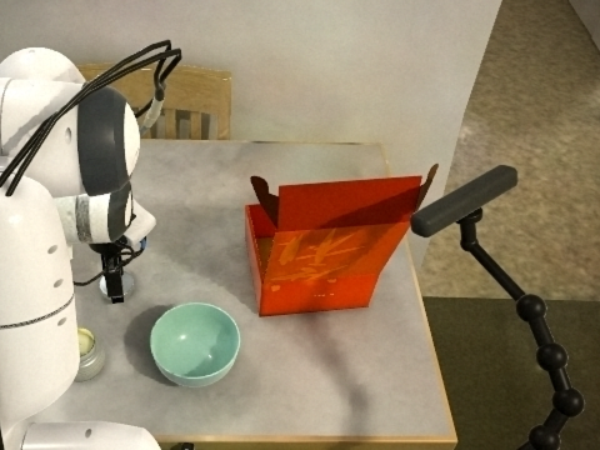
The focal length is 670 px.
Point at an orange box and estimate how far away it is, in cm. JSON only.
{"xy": [299, 235], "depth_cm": 101.2}
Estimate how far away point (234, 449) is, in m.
1.096
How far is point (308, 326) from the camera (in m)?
1.234
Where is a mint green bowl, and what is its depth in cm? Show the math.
Location: (190, 361)
Edge pixels: (150, 345), (239, 345)
Span in the image = 239 − 150 = 89 px
Actual span ≈ 15.0 cm
Distance = focal length × actual span / span in the image = 670 × 15.0 / 89 = 112.9 cm
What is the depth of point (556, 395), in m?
0.781
